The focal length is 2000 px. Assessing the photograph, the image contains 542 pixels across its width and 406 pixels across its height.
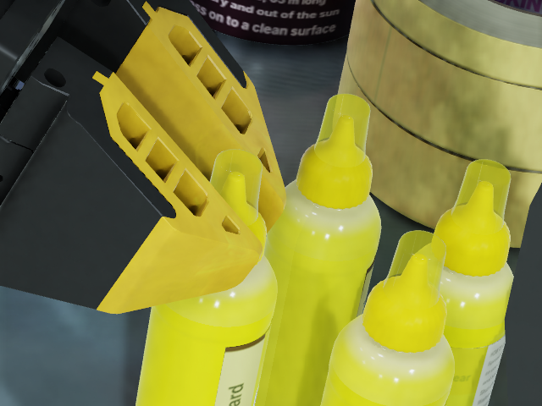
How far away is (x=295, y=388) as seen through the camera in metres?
0.59

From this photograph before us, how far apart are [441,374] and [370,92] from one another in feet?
0.69

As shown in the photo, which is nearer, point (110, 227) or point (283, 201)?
point (110, 227)

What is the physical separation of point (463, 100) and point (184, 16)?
0.18m

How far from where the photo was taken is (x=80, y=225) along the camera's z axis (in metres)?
0.48

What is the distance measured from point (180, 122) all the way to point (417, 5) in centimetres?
17.7

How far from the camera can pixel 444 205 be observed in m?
0.71

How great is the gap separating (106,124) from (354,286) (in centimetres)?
12.0

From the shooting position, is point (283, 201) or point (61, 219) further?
point (283, 201)

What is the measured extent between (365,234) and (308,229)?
1.7 cm

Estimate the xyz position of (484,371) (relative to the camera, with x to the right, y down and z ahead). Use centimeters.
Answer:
(6.0, 4.7, 55.8)

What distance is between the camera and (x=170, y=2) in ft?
1.71

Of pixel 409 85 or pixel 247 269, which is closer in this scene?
pixel 247 269

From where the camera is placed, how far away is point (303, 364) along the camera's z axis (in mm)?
581

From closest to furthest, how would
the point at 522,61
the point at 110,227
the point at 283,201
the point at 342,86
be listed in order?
1. the point at 110,227
2. the point at 283,201
3. the point at 522,61
4. the point at 342,86

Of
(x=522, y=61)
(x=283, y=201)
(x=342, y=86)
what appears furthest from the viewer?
(x=342, y=86)

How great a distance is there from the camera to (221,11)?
0.79 meters

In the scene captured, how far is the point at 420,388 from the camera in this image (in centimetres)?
51.4

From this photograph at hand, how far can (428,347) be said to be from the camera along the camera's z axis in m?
0.51

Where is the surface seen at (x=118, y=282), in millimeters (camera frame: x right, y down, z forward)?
(-37, 19, 491)

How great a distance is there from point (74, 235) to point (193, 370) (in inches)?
2.44

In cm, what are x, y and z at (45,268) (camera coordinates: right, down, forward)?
(-5.6, 1.6, 49.3)

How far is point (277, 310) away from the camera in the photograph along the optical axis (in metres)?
0.57
